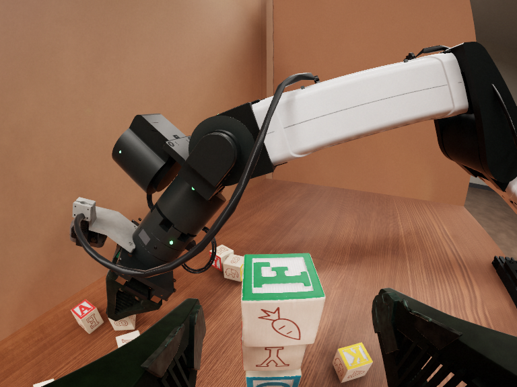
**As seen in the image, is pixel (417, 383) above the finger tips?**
no

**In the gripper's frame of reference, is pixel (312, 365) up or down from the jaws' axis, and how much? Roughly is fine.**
down: 18 centimeters

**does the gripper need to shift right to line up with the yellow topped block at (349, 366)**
yes

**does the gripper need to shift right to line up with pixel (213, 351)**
no

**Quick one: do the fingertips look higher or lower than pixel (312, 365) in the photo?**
higher

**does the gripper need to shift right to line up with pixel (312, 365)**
yes

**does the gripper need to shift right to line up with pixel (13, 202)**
no

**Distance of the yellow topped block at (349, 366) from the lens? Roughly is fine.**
18 centimeters

